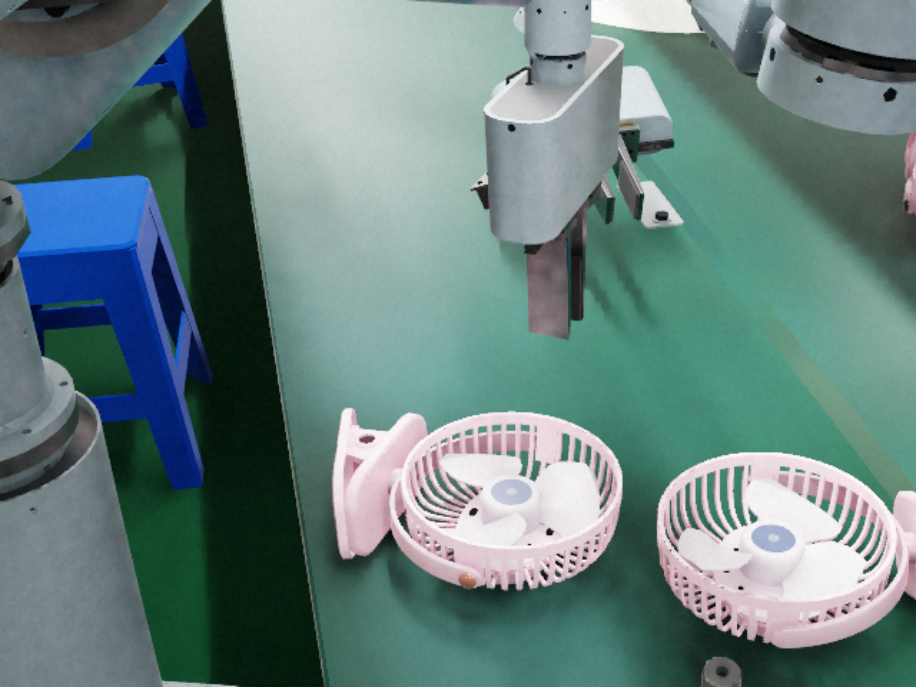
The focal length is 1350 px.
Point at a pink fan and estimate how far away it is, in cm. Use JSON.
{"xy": [513, 551], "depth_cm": 88.6}
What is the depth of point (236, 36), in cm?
201.2
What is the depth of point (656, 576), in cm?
96.2
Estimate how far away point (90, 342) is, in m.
2.749
